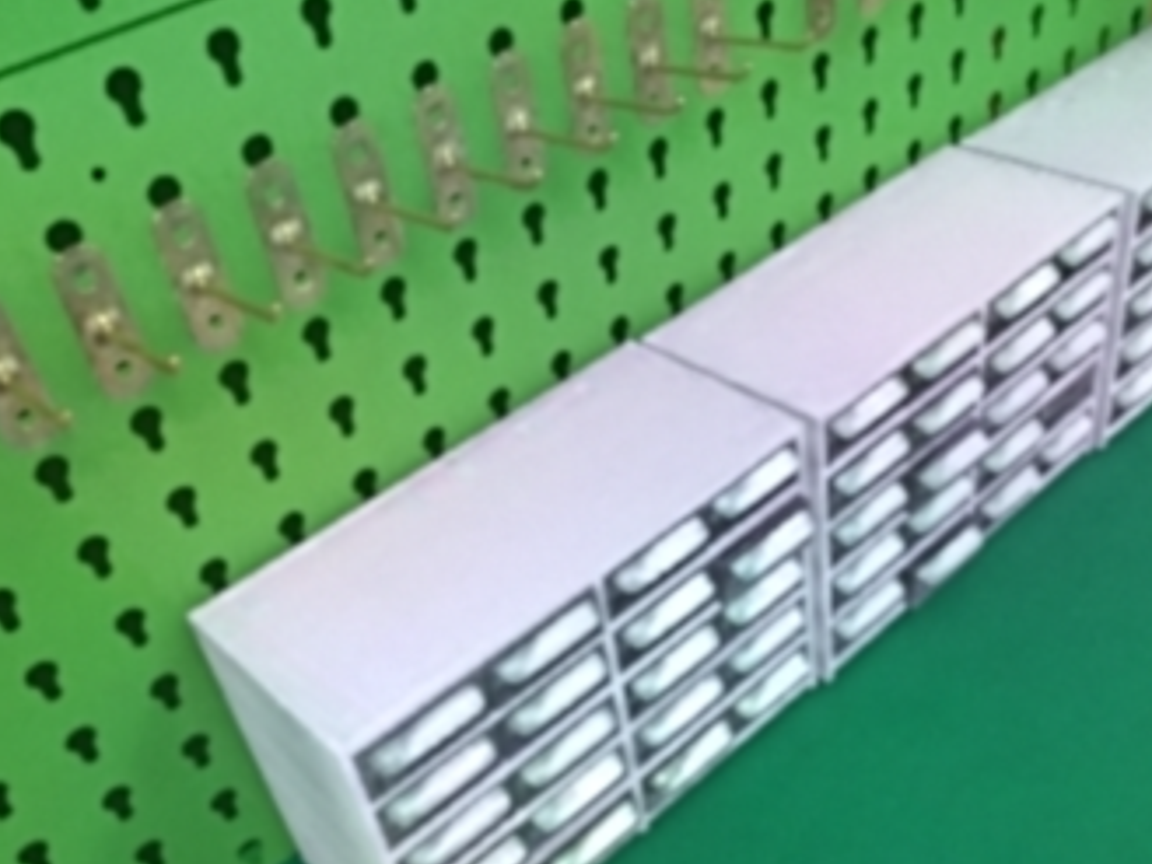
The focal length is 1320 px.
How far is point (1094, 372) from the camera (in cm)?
100.2
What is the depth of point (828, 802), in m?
0.828
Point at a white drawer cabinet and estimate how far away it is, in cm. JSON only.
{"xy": [660, 589], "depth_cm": 73.3}
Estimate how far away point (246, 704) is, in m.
0.711
